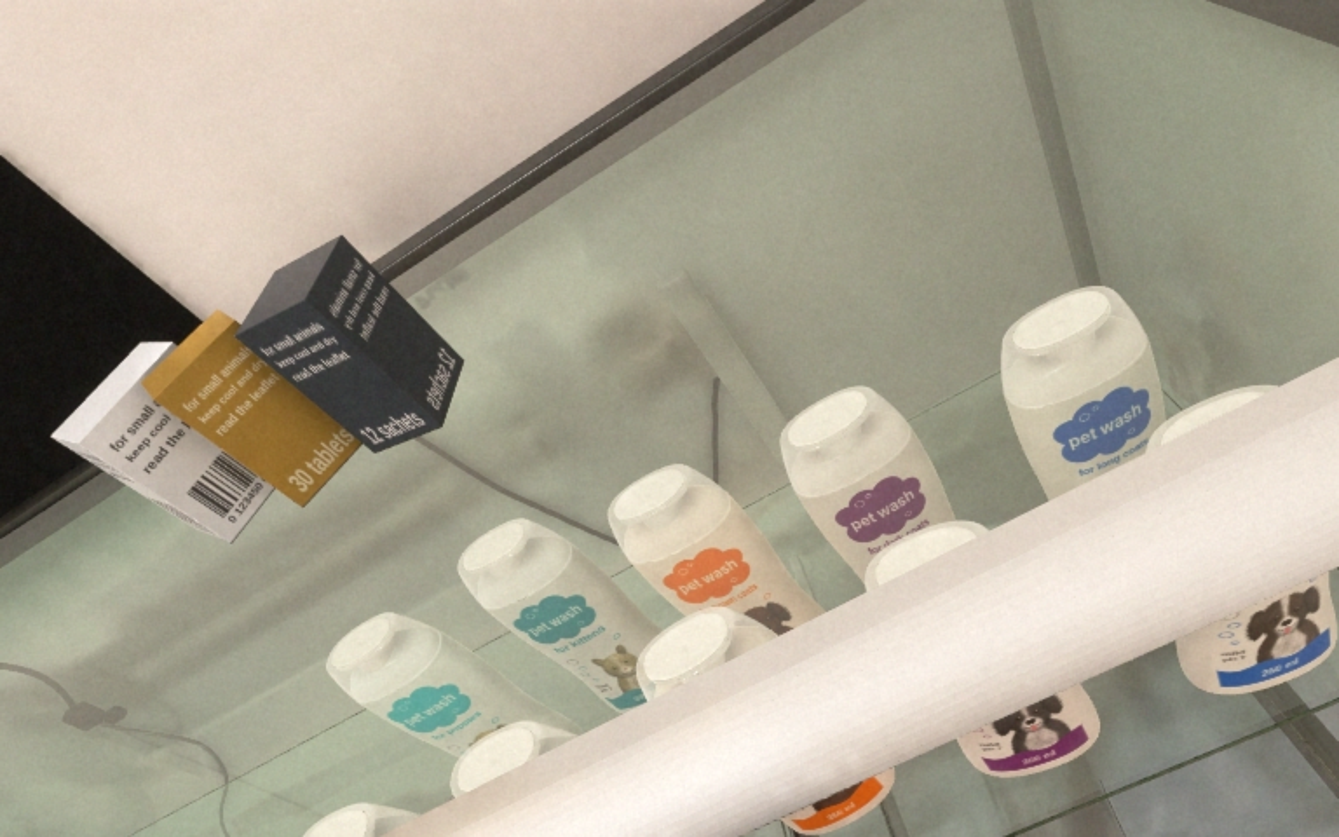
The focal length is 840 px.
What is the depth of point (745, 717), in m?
0.269
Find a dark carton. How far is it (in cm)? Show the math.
Pixel: (373, 339)
Edges: (273, 273), (446, 417)
Size in the image = √((446 - 273)² + (417 - 273)²) = 225 px
Real size ≈ 12.9 cm
Depth = focal length × real size / size in the image = 840 × 12.9 / 225 = 48.2 cm
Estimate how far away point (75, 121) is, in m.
0.626
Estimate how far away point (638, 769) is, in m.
0.276
